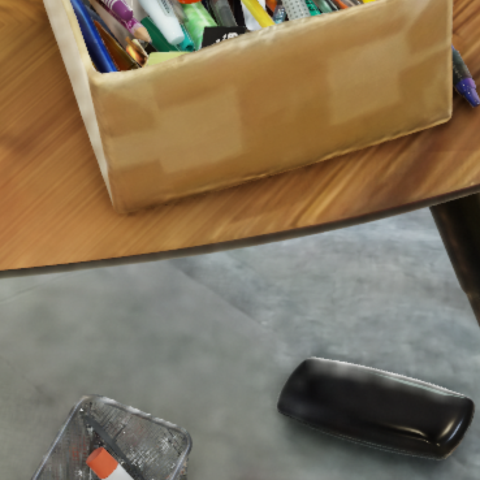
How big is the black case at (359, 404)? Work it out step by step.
Physical size ≈ 15.9 cm
Endpoints: (283, 385), (468, 431)
Size in pixels = √((468 − 283)² + (431 − 385)²) = 191 px
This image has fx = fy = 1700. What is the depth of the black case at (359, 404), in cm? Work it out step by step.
Distance from the camera = focal length × physical size / size in pixels = 1700 × 15.9 / 191 = 141.5 cm
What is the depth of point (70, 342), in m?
1.475
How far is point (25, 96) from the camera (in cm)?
102.0
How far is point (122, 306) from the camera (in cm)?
148.8
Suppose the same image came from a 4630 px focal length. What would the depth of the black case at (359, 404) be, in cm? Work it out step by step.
Distance from the camera = focal length × physical size / size in pixels = 4630 × 15.9 / 191 = 385.4 cm
